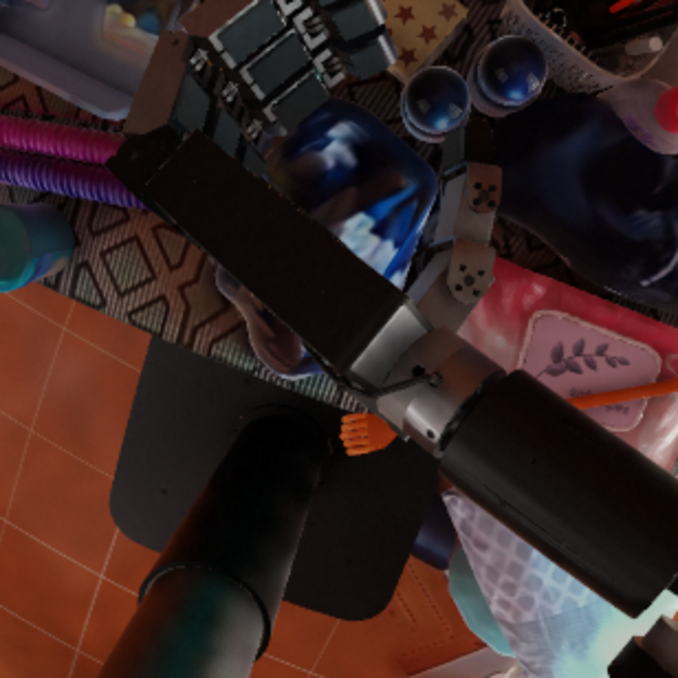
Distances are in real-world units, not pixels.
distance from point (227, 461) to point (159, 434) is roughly 282 mm
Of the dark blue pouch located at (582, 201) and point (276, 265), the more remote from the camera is the dark blue pouch located at (582, 201).
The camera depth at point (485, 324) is 478 mm.
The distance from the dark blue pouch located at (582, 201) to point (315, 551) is 1087 mm.
